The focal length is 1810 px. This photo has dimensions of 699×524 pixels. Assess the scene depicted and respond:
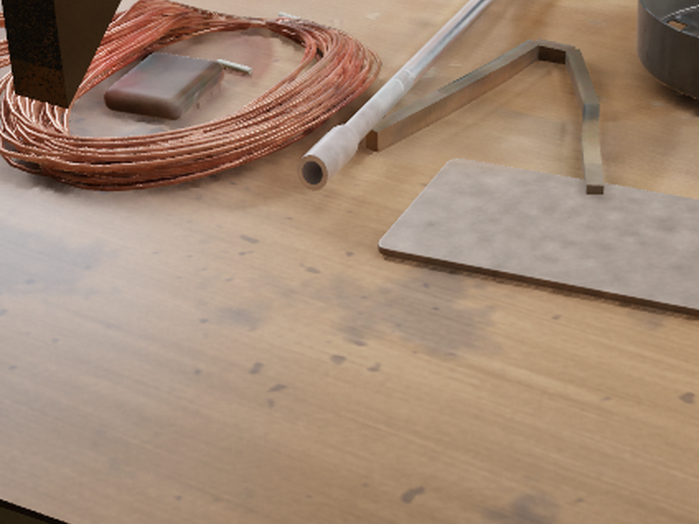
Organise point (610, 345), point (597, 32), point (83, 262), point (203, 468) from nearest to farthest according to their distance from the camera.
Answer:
point (203, 468), point (610, 345), point (83, 262), point (597, 32)

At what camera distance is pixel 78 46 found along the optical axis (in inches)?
19.84

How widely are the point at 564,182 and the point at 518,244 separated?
6.8 cm

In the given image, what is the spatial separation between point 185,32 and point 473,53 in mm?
173

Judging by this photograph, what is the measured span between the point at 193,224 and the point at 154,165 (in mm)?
43

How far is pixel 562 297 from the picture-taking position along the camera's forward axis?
824 mm

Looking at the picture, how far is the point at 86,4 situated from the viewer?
0.502 metres

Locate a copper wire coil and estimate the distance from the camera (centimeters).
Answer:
(157, 15), 104.4 centimeters

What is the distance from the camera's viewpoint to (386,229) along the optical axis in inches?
34.80

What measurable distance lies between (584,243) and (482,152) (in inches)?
4.51

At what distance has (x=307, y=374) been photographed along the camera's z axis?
779mm

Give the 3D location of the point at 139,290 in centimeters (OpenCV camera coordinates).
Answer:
(-9.7, 1.3, 84.3)

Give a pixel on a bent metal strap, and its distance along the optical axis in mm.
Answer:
(393, 124), 956 mm

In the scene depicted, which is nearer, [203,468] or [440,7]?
[203,468]

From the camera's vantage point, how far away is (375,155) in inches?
37.47

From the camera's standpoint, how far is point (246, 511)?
70.1cm

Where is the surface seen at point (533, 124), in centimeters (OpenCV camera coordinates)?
(9.9, -7.4, 97.7)

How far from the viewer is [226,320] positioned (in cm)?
81.9

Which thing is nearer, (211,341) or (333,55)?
(211,341)
